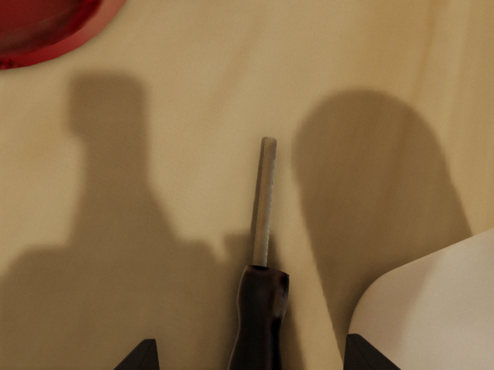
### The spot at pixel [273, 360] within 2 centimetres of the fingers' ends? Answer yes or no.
no

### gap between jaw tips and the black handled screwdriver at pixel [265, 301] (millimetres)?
37 millimetres

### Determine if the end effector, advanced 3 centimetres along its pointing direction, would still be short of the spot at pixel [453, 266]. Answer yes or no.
no

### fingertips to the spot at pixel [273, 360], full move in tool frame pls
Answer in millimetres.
right by 8 millimetres / down by 25 millimetres / forward by 22 millimetres

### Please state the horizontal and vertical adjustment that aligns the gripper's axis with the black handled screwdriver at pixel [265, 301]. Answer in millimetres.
right by 6 millimetres / down by 11 millimetres

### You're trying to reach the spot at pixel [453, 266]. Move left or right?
right

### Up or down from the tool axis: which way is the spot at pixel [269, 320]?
down

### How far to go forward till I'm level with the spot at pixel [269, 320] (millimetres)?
31 millimetres

